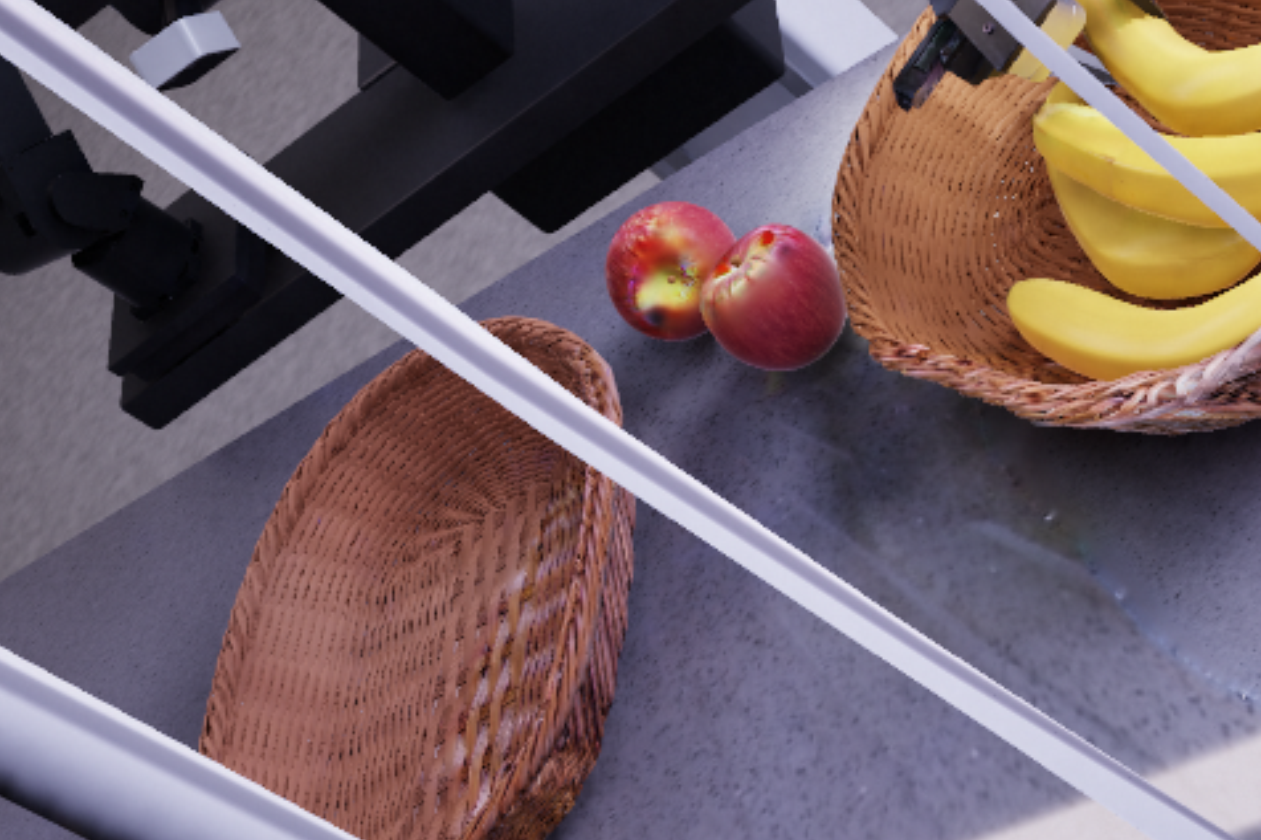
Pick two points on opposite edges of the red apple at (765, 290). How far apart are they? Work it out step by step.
True size ≈ 7.8 cm
Edge pixels: (726, 250), (827, 352)
Size in pixels = √((827 - 726)² + (352 - 250)²) = 144 px
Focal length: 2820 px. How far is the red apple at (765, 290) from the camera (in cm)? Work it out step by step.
Depth = focal length · true size / size in pixels = 2820 · 7.8 / 144 = 152.8 cm
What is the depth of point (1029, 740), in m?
0.680
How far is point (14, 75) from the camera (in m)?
1.739
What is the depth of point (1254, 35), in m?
1.424
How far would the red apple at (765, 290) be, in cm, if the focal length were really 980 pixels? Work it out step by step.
Depth = focal length · true size / size in pixels = 980 · 7.8 / 144 = 53.1 cm
